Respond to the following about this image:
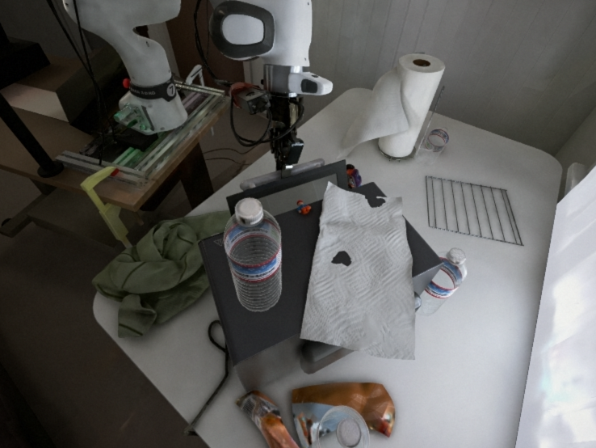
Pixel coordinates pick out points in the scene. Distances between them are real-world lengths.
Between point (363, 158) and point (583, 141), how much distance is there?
3.015 ft

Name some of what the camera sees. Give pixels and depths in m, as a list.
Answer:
- water bottle (250,272): 0.338 m
- orange snack bag (261,403): 0.523 m
- green towel (159,277): 0.614 m
- white paper towel roll (400,124): 0.833 m

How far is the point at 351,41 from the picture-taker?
5.142 ft

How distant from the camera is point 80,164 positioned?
83.3cm

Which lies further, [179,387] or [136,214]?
[136,214]

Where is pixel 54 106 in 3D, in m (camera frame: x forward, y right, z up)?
(1.045, -0.879, 0.429)

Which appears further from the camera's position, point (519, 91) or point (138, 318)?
point (519, 91)

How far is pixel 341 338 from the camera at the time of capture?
422 mm

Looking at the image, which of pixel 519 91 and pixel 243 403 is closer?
pixel 243 403

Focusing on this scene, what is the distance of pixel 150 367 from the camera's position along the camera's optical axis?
1.905 feet

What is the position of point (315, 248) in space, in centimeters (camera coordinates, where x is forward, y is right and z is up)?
(50.3, 2.8, -3.7)

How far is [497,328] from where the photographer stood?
641 millimetres

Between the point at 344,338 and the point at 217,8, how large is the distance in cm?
54.1

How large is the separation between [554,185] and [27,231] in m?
2.356

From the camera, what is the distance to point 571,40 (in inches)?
42.43

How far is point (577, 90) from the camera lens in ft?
3.838

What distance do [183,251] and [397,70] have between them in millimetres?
710

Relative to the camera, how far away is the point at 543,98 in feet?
4.108
